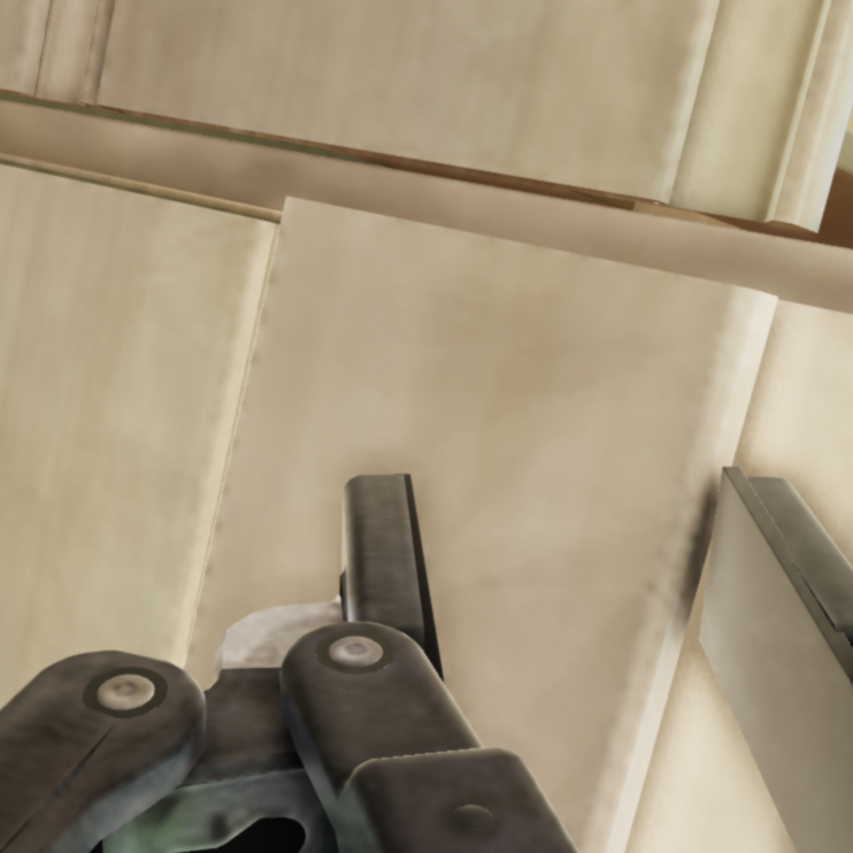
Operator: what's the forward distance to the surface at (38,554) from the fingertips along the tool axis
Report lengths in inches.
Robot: 13.4 in more.
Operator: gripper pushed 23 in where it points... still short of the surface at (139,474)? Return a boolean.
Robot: false
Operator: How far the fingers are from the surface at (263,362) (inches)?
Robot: Roughly 2.0 in.
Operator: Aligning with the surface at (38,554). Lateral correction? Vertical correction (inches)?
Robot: Roughly 4.7 in left and 6.9 in down.
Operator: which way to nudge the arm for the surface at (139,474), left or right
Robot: Left, that's it.
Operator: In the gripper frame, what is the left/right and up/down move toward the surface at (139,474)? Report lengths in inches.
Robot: You'd move 3.2 in left and 5.4 in down.
